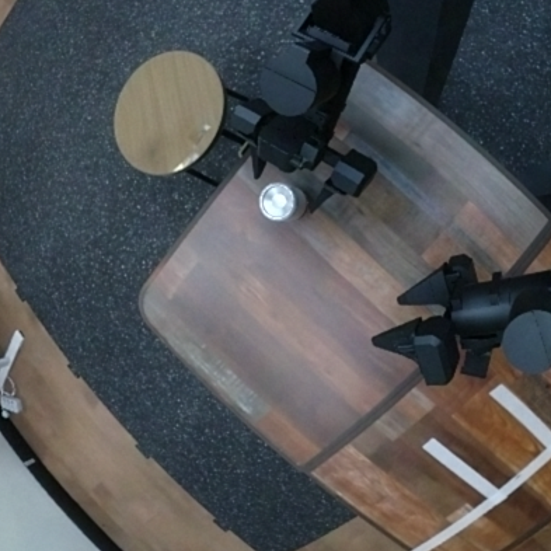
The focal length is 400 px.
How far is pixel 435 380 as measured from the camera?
0.352m

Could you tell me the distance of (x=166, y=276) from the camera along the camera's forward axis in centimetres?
69.3

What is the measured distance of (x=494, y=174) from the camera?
0.518 m

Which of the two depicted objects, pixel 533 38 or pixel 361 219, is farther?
pixel 533 38

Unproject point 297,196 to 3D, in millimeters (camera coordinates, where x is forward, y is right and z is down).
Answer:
(534, 31, -107)

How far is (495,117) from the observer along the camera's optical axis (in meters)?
1.084

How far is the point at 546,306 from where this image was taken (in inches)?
10.61

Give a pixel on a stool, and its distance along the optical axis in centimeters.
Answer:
(154,104), 92.4 centimeters

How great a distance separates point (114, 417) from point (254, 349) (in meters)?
1.358

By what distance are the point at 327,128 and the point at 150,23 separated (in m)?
1.438

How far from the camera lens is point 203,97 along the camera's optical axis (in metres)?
0.884

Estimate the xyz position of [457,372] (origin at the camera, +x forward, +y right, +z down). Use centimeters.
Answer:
(57.2, 28.6, 15.8)

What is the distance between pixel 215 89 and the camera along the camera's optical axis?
873 mm

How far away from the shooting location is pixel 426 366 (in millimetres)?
350

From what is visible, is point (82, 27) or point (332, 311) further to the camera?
point (82, 27)

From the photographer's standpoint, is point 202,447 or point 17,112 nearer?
point 202,447

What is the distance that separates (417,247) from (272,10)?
3.841 ft

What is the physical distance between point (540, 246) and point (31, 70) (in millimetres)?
2256
